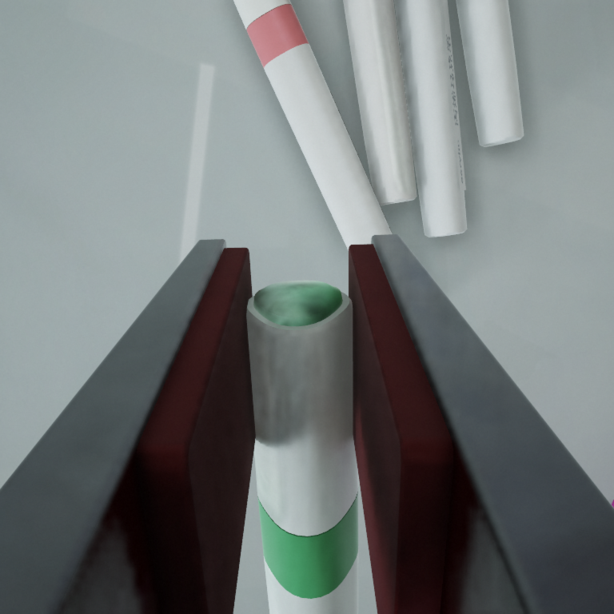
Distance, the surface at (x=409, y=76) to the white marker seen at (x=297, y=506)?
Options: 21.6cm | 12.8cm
12.8cm
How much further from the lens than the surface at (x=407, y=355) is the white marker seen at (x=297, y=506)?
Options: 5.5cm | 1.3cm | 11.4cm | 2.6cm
2.6cm
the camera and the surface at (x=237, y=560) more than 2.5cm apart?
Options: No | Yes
Yes
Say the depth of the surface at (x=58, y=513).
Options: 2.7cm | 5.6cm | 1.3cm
2.7cm
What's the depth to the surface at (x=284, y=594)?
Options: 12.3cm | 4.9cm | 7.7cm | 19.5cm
7.7cm
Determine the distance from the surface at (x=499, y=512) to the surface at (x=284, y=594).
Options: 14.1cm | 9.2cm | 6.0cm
6.0cm
